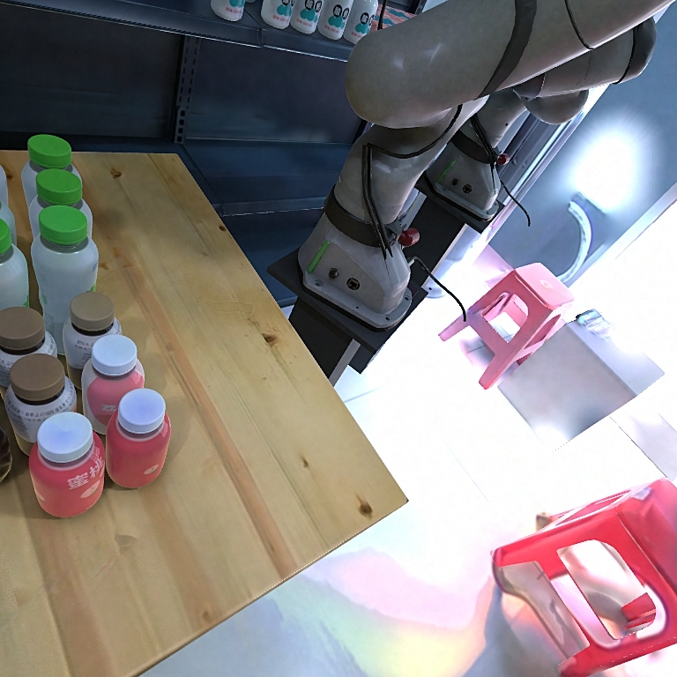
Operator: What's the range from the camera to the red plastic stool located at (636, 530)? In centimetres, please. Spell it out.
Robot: one hundred thirteen centimetres
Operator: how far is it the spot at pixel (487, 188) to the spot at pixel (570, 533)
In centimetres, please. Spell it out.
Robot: ninety-five centimetres
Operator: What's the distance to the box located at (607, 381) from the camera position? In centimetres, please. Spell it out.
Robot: one hundred sixty-three centimetres
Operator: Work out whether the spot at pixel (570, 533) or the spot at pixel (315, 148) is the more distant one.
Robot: the spot at pixel (315, 148)
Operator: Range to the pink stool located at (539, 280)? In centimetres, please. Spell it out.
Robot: one hundred eighty-one centimetres
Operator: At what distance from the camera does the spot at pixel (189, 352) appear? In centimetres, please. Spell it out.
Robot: sixty-two centimetres
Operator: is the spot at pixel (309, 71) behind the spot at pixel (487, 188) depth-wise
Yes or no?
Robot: yes
